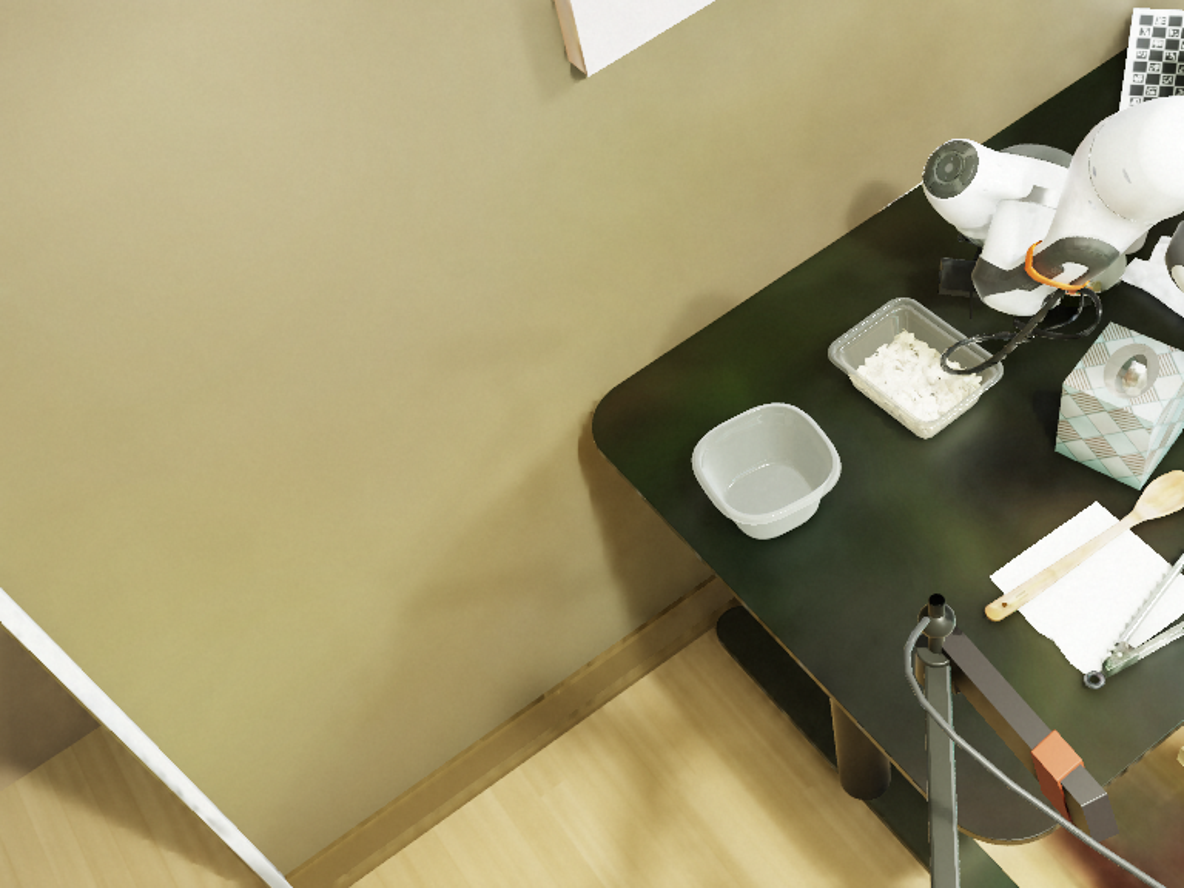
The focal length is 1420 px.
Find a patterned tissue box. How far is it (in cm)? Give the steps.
Position in the image: (1146, 387)
Opposite edges: (1094, 468), (1154, 339)
Apparent size = √((1154 - 1094)² + (468 - 339)²) = 142 px
True size ≈ 16.9 cm
Depth = focal length · true size / apparent size = 1420 · 16.9 / 142 = 169.0 cm
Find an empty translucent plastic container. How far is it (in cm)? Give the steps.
Position in the image: (765, 472)
Opposite edges: (717, 507), (821, 428)
Apparent size = √((821 - 717)² + (507 - 428)²) = 131 px
True size ≈ 16.3 cm
Depth = focal length · true size / apparent size = 1420 · 16.3 / 131 = 176.7 cm
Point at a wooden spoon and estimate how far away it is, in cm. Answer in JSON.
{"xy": [1172, 491], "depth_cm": 166.9}
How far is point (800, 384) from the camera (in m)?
1.873
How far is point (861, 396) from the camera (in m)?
1.842
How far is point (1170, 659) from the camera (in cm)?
155.0
